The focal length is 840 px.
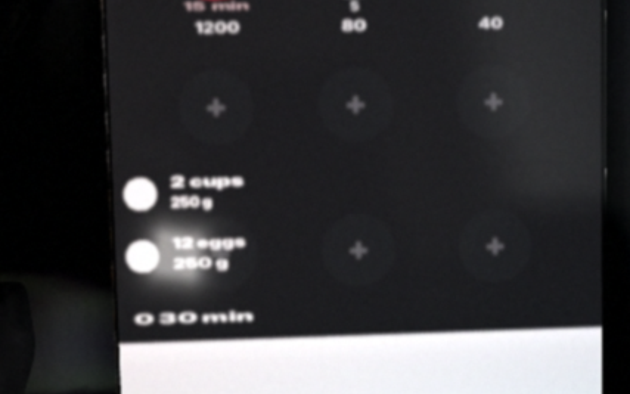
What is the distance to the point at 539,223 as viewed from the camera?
12.3cm

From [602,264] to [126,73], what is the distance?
74 millimetres

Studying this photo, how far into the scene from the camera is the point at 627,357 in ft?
0.440

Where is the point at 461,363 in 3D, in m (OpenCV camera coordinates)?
(0.021, 0.024, 0.123)

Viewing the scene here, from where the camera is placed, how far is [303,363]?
0.122 metres

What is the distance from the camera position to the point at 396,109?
0.396 ft

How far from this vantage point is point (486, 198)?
0.122 metres

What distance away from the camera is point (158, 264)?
12.0 centimetres

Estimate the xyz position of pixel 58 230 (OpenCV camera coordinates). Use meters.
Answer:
(-0.039, 0.005, 0.129)

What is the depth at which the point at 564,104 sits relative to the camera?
0.122 metres

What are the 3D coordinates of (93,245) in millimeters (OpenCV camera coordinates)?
(-34, 7, 129)

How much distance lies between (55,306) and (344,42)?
0.195 feet

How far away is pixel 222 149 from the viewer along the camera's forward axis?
120 mm

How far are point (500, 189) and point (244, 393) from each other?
4.7cm

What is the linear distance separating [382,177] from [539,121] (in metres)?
0.024

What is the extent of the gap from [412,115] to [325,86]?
1.3 cm

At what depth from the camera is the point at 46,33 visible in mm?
128

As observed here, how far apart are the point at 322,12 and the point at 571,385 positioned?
6.5 centimetres
